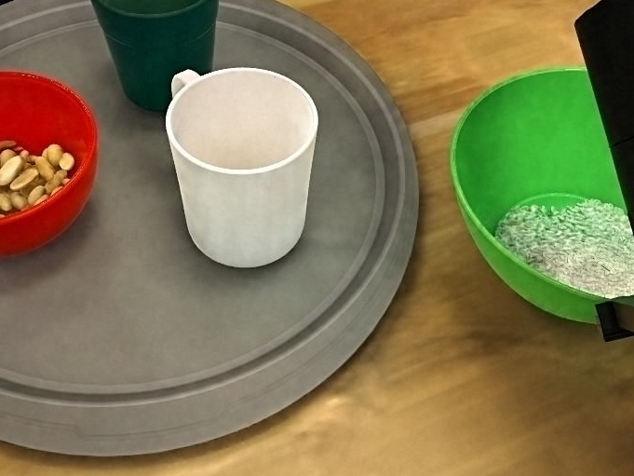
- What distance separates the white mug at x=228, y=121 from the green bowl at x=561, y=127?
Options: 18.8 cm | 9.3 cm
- 18.8 cm
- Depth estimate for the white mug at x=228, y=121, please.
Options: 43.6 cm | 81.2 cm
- 43.6 cm
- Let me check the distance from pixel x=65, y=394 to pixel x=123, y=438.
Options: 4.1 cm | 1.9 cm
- 4.1 cm
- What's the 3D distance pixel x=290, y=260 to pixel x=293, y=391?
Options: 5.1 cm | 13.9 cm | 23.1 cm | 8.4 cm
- 8.4 cm
